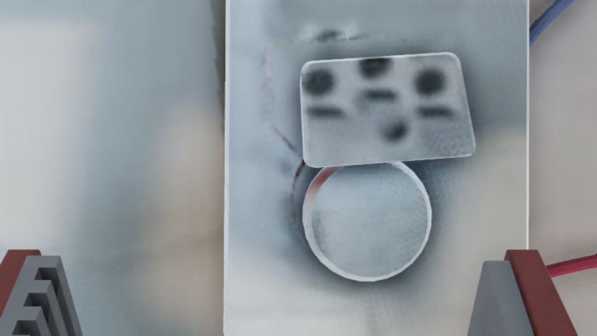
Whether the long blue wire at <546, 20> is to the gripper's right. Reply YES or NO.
YES
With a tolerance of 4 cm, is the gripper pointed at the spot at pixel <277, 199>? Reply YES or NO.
YES
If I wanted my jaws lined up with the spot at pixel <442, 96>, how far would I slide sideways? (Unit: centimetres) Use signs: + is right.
+2.8
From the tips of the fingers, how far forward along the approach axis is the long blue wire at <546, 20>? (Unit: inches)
3.8
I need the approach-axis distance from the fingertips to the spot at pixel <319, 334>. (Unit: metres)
0.033
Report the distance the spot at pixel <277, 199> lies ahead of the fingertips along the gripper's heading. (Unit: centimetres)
4.9
